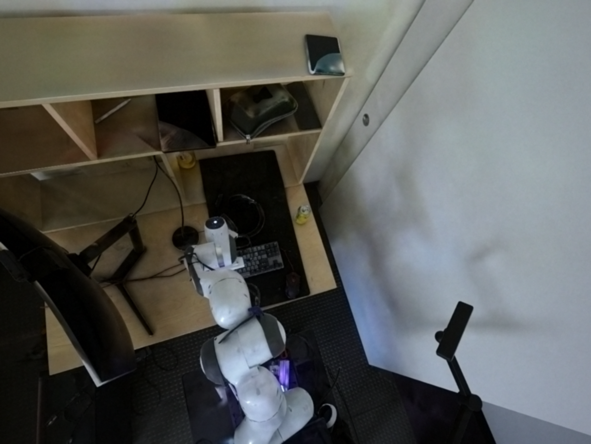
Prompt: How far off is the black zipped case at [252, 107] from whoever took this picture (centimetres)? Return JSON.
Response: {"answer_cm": 94.7}

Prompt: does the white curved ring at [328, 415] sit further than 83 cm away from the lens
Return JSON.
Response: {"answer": true}

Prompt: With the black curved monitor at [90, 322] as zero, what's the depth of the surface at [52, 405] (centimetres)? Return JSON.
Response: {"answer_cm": 55.7}

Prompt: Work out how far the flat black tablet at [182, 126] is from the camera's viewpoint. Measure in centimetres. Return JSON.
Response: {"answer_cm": 99.8}

